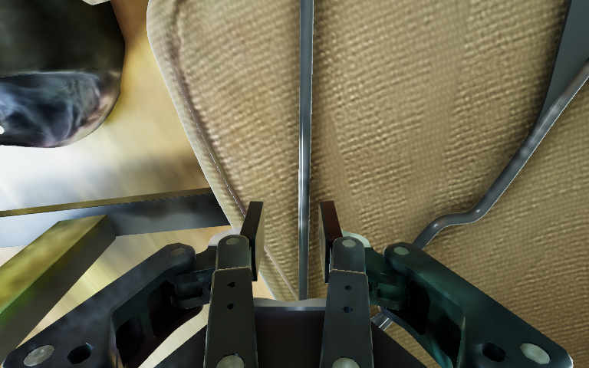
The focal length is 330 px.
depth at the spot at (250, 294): 9 centimetres
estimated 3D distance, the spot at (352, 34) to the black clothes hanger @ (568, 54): 10 centimetres
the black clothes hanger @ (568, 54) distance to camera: 15 centimetres
